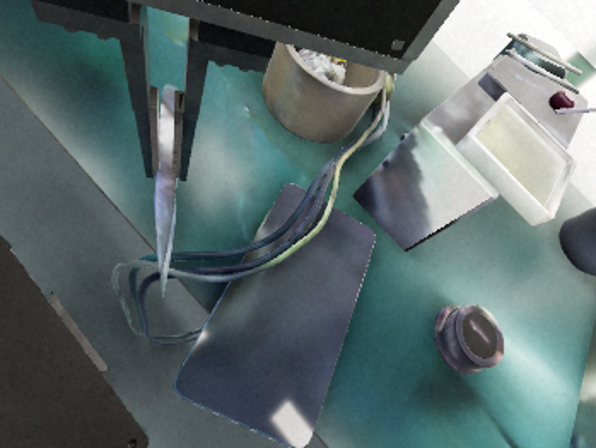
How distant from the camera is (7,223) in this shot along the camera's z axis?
2.812 ft

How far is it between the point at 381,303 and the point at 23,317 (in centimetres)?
55.1

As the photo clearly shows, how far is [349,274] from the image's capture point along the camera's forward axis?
22.2cm

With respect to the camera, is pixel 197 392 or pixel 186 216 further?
pixel 186 216

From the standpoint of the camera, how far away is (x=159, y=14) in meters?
0.28

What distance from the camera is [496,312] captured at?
0.26 meters

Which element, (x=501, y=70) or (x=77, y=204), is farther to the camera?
(x=77, y=204)

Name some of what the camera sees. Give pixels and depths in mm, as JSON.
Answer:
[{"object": "dark flat slab", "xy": [246, 344], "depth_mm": 181}, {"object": "grey reflective box", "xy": [436, 183], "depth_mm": 208}, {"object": "white rectangular tray", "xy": [525, 156], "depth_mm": 202}]

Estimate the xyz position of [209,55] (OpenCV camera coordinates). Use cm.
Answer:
(-2.8, -5.3, 11.2)

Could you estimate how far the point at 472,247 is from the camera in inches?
11.31

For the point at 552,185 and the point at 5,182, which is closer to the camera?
the point at 552,185

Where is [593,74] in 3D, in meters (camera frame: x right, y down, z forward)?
(0.526, -0.259, 0.581)

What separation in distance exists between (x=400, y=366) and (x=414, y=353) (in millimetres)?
15

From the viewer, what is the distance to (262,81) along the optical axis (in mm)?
289

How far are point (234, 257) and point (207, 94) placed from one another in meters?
0.13

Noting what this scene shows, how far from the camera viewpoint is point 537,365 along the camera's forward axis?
25.3cm

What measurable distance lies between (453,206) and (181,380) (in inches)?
7.25

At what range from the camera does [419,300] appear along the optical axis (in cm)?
24.4
